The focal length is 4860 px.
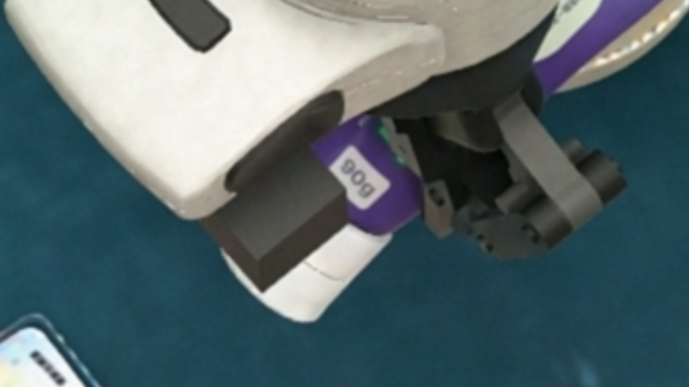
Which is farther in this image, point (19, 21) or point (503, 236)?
point (503, 236)

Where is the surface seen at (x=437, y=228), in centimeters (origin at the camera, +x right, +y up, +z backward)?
(2.3, -0.9, -121.0)

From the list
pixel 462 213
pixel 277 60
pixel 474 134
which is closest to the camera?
pixel 277 60

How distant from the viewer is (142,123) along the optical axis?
102.4 cm

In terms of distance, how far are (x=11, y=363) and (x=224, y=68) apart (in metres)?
0.332

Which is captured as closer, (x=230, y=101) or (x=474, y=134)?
(x=230, y=101)

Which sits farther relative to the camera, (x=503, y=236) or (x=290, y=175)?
(x=503, y=236)

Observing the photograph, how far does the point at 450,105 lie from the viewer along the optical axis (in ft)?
3.580

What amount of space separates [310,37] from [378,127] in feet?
0.626

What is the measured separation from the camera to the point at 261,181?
1045mm

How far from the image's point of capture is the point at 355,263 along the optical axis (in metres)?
1.223

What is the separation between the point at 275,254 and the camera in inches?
41.18

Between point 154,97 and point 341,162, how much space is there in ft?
0.630

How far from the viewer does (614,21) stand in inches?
46.94

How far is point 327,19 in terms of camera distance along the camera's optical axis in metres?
1.017

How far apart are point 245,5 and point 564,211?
127 millimetres

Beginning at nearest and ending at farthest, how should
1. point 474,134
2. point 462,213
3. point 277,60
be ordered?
1. point 277,60
2. point 474,134
3. point 462,213

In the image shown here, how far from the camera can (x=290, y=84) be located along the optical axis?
3.339 ft

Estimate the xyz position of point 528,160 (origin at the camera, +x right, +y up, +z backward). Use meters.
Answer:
(0.042, 0.008, -1.117)

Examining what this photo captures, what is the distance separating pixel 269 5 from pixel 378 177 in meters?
0.193

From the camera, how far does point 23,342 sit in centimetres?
134.0

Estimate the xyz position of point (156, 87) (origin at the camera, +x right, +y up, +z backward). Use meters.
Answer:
(-0.040, 0.022, -1.024)

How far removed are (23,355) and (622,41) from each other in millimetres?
188
